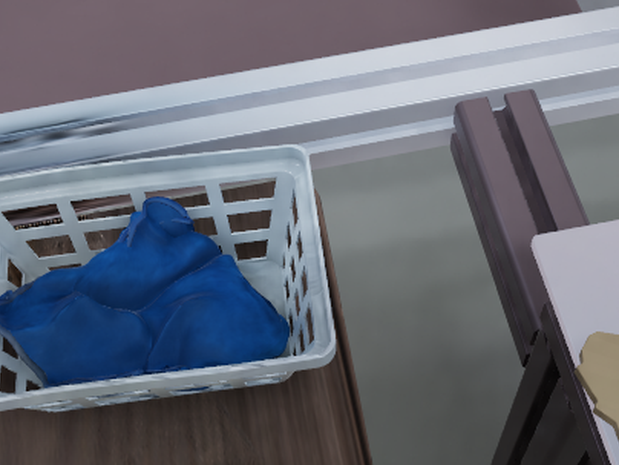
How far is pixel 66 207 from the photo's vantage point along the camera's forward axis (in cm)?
38.6

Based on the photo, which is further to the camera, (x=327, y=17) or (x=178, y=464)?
(x=327, y=17)

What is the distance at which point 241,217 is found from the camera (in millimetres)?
437

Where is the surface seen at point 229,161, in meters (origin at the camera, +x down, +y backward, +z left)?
(-0.030, -0.382, 0.034)

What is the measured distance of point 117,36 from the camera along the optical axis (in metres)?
0.685

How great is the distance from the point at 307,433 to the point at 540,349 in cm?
10.3

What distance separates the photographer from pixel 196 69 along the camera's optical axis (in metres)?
0.662

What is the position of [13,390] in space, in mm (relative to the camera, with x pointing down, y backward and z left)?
(68, -397, 128)

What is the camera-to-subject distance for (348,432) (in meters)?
0.378

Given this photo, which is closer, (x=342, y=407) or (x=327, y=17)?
(x=342, y=407)

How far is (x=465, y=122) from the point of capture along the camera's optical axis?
41.5 centimetres

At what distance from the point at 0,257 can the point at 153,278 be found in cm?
6.5

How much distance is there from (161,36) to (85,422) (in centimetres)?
37.5

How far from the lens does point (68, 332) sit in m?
0.368

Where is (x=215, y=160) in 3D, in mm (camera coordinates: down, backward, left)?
(-31, -380, 40)

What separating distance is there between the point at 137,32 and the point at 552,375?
17.49 inches

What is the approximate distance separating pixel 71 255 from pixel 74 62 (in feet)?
1.011

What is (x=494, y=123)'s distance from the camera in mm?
413

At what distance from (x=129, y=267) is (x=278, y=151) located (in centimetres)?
8.1

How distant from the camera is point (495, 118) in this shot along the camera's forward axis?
0.415 m
